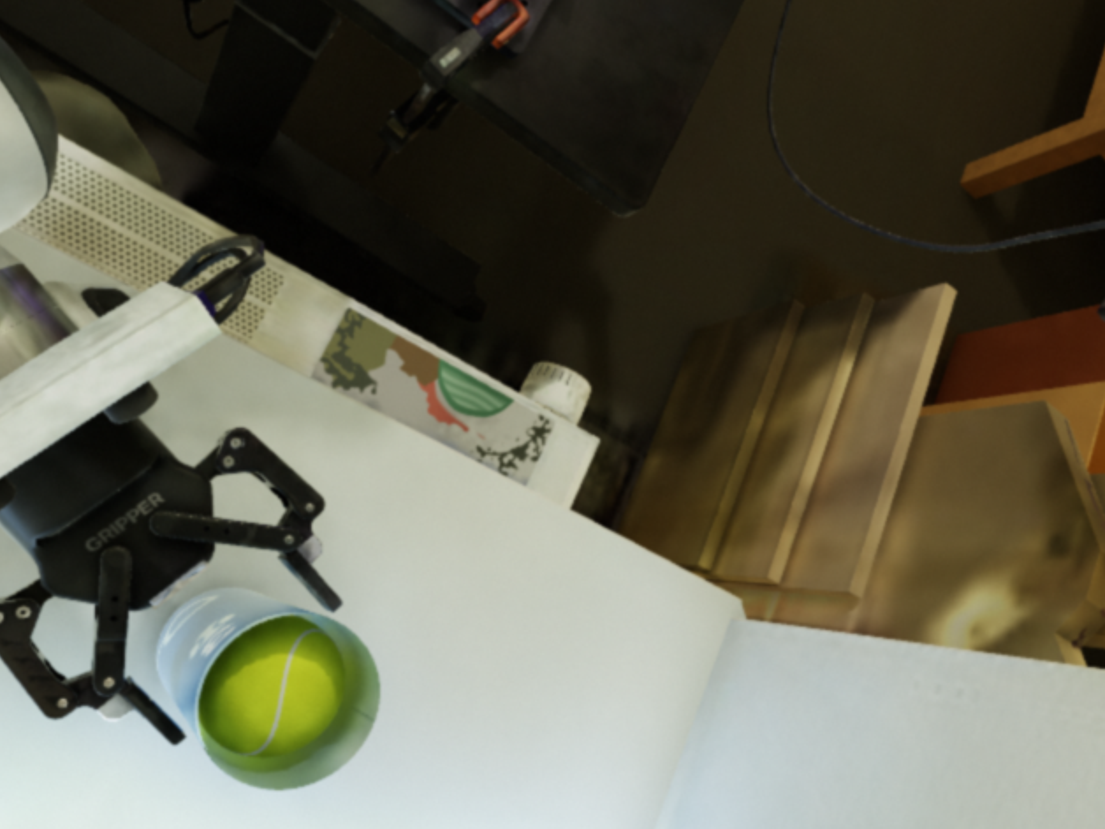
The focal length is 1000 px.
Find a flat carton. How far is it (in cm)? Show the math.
Position in the image: (863, 416)
Edges: (781, 593), (951, 311)
Size in pixels = sqrt((951 - 781)^2 + (593 - 311)^2) = 329 px
Physical size ≈ 42.4 cm
Depth = focal length * physical size / size in pixels = 1000 * 42.4 / 329 = 128.9 cm
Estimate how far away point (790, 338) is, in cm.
148.9
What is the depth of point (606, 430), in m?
1.623
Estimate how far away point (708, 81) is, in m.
1.775
